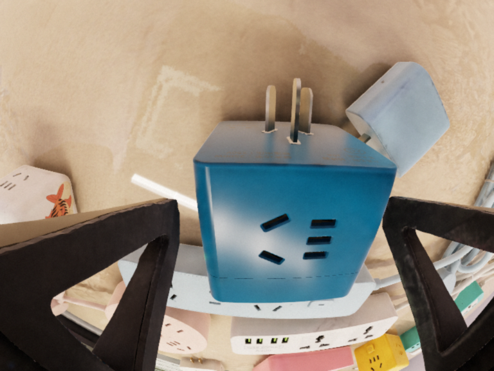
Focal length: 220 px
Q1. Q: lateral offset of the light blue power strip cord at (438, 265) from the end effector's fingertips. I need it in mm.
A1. 151 mm right

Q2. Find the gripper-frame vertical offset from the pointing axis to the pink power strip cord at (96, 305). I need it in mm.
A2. 139 mm down

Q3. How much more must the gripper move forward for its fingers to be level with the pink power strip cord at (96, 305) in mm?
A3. 35 mm

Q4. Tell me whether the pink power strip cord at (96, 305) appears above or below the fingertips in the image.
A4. below

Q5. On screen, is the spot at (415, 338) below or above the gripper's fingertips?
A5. below

